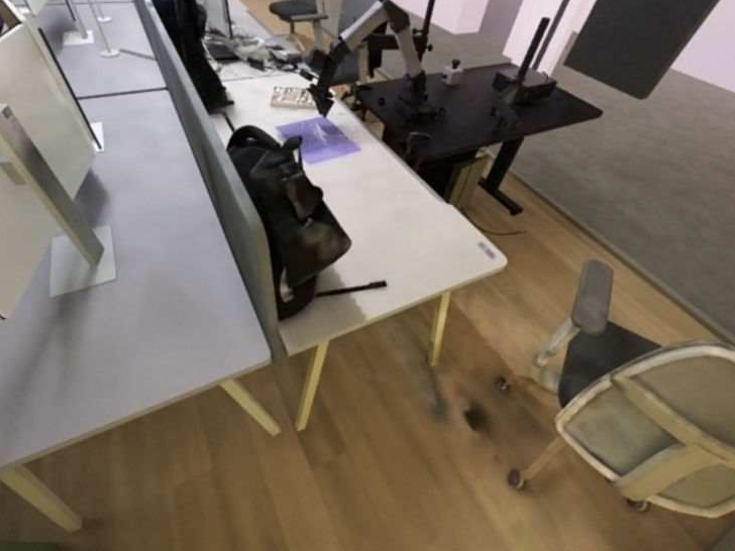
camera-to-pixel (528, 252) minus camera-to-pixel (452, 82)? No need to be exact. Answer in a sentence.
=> Along the optical axis, pixel (528, 252) is offset behind pixel (452, 82) by 40 cm.
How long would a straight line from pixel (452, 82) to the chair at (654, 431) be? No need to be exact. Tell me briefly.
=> Straight-line distance, pixel (452, 82) to the chair at (654, 431): 173 cm.
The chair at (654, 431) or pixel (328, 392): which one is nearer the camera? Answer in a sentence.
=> Of the two, the chair at (654, 431) and pixel (328, 392), the one nearest the camera is the chair at (654, 431).
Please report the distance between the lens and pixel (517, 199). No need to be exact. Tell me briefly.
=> Pixel (517, 199) has a depth from the camera of 263 cm.
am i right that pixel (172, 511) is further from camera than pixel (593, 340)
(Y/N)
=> N.
